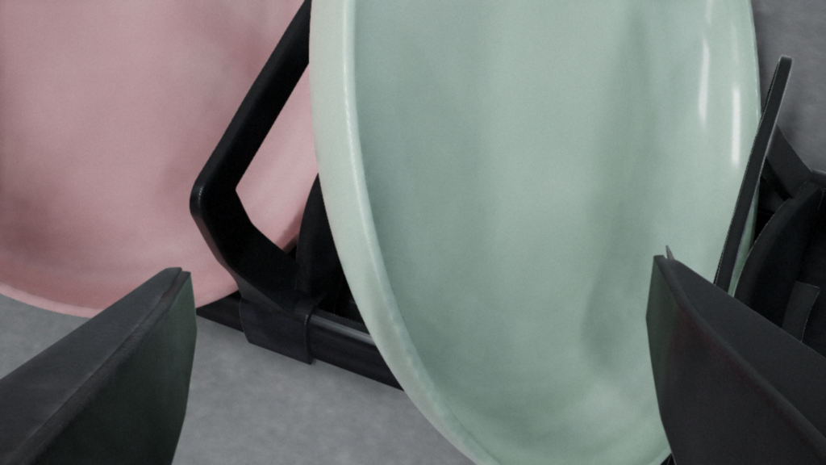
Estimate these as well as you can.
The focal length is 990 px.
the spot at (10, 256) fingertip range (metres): 0.18
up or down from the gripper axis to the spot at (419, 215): down
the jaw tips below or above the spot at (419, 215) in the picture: below
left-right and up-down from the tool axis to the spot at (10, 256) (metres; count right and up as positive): -0.11, -0.07
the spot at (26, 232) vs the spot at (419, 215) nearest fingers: spot at (419, 215)
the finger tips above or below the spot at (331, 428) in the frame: above
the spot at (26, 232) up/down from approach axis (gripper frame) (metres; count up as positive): -0.07
